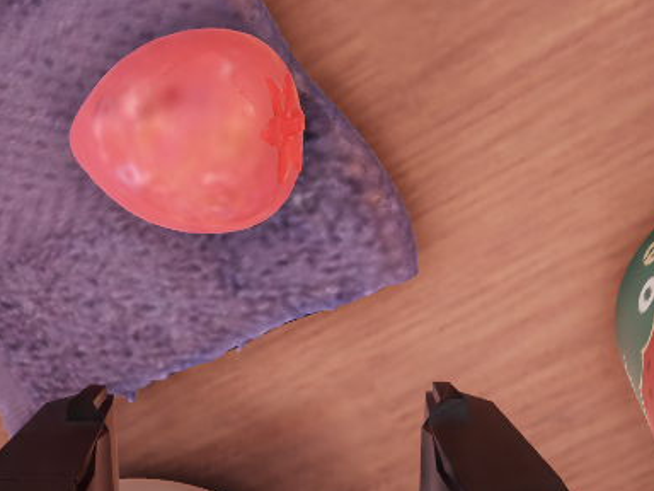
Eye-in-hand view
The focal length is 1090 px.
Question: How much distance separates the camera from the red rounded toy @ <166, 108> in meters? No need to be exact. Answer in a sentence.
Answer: As far as I can tell, the red rounded toy @ <166, 108> is 0.19 m from the camera.

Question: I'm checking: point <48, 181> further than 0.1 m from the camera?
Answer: Yes

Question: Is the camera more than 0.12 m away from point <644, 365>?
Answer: Yes

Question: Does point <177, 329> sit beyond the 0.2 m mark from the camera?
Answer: Yes

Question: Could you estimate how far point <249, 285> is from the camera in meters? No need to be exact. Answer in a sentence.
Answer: Point <249, 285> appears at a camera distance of 0.24 m.

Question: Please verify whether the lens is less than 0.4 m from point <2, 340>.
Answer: Yes

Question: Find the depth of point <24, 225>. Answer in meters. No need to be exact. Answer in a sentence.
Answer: In this image, the depth of point <24, 225> is roughly 0.24 m.

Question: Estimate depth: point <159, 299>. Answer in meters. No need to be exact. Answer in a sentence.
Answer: From where the picture was taken, point <159, 299> is about 0.24 m away.

